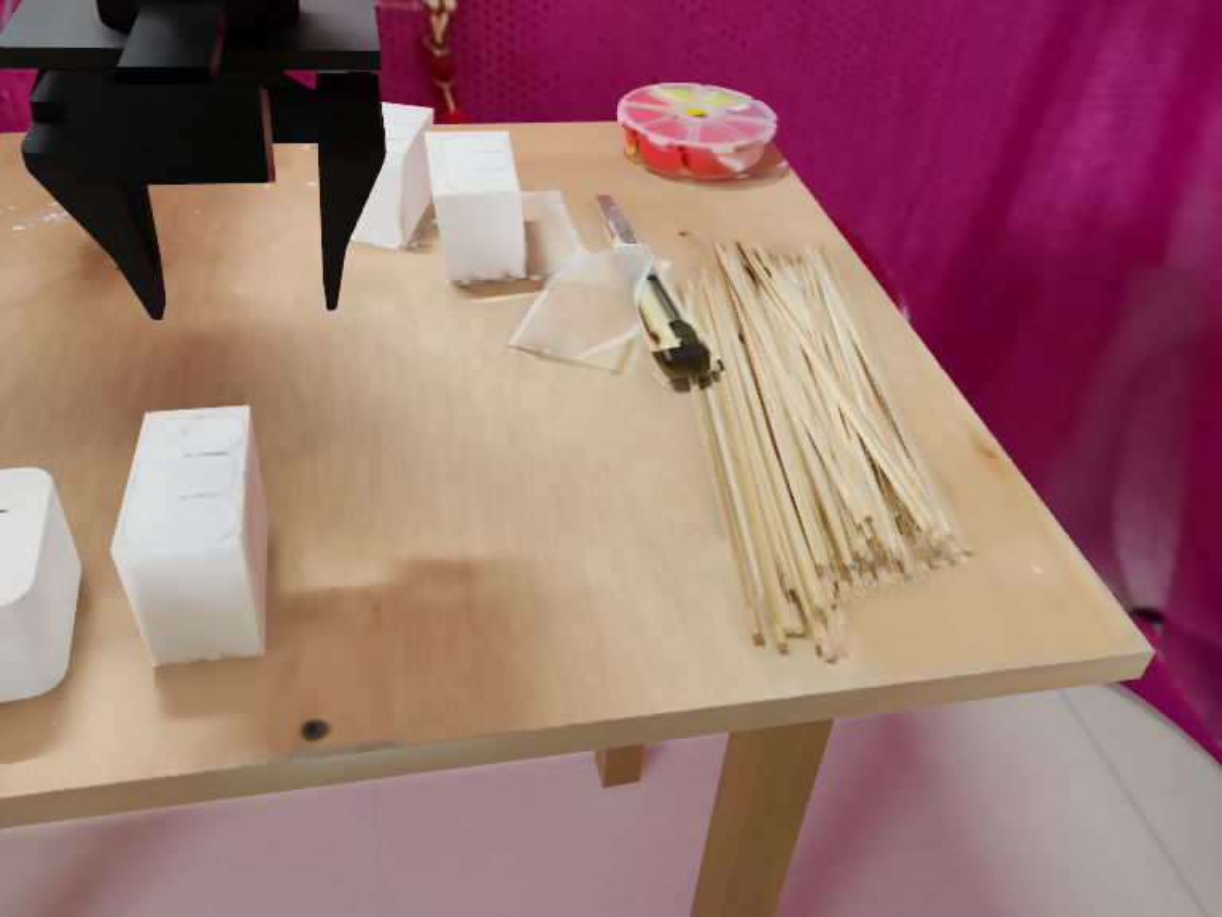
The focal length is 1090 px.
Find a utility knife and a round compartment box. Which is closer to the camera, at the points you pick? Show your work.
Utility knife: at (677, 362), depth ~ 52.5 cm
Round compartment box: at (657, 118), depth ~ 72.2 cm
Depths: 52.5 < 72.2
Closer to the camera: utility knife
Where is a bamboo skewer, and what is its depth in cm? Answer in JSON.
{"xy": [902, 429], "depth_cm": 51.1}
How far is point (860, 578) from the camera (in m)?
0.43
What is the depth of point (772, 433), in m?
0.49
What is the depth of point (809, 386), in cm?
51.9
